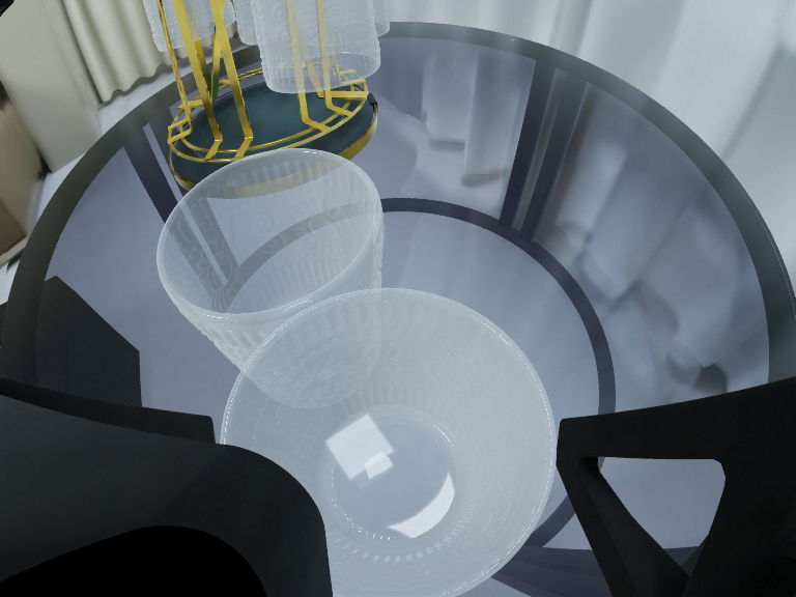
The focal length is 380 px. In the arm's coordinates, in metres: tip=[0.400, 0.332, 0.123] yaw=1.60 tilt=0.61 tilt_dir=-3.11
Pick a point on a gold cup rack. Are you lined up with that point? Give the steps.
Gold cup rack: pixel (217, 12)
Going straight down, the gripper lands at: (388, 477)
Offset right in the picture ≈ -0.108 m
Offset up in the picture ≈ 0.217 m
Picture right, in the arm's axes = (cos(yaw), sin(yaw)) = (cos(1.60), sin(1.60)) = (-0.029, 1.000)
Picture up, in the arm's axes = (-sin(yaw), cos(yaw)) = (-1.000, -0.029)
Move = offset right × picture right + offset up × picture up = -0.108 × (-0.029, 1.000) + 0.217 × (-1.000, -0.029) = (-0.214, -0.114) m
Goal = tip + move = (0.400, 0.332) + (-0.214, -0.114) = (0.186, 0.218) m
Distance to move = √((-0.214)² + (-0.114)²) = 0.242 m
Lined up (within 0.02 m)? 0.242 ≥ 0.02, so no
